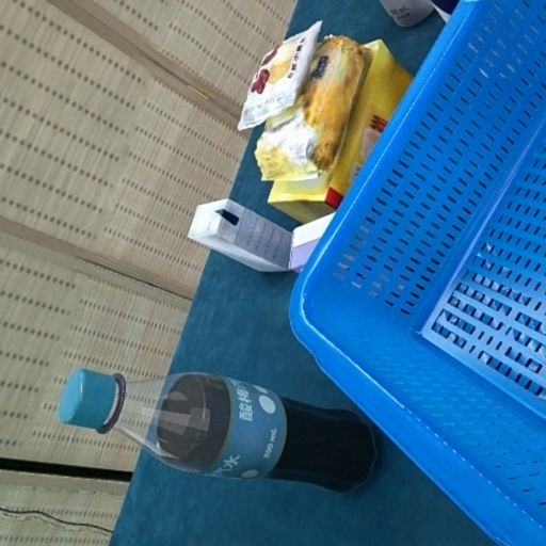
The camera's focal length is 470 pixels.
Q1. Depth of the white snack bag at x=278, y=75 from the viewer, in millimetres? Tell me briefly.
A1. 430 mm or so.

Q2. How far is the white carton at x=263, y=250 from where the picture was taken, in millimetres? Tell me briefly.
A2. Maybe 510 mm.

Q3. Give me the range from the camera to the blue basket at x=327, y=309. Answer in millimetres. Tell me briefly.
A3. Maybe 345 mm.

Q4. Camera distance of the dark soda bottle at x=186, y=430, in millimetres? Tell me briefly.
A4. About 264 mm from the camera.

